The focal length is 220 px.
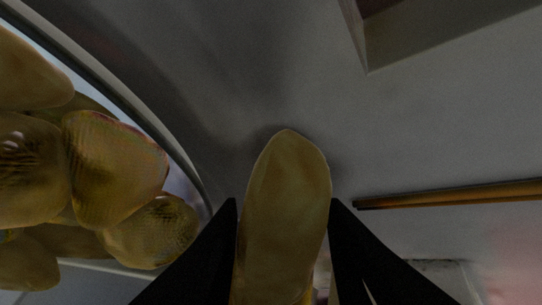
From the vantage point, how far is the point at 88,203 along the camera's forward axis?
0.09 metres

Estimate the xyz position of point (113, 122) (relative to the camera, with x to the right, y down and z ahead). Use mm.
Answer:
(-56, -11, 80)

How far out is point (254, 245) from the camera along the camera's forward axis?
0.07m

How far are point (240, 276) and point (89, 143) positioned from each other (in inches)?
2.84

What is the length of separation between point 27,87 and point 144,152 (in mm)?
38

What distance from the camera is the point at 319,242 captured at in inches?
3.10

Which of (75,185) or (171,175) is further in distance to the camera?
(171,175)

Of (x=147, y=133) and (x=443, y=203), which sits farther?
(x=443, y=203)

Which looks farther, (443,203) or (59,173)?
(443,203)

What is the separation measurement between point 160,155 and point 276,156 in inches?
2.21

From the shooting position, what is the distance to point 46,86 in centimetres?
7.2

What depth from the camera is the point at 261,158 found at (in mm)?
78

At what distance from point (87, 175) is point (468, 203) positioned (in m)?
0.16

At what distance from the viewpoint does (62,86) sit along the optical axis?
76 millimetres

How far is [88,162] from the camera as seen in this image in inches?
3.29

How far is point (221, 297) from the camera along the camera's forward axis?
0.08m

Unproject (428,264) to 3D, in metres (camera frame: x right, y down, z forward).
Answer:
(0.116, 0.083, 0.164)
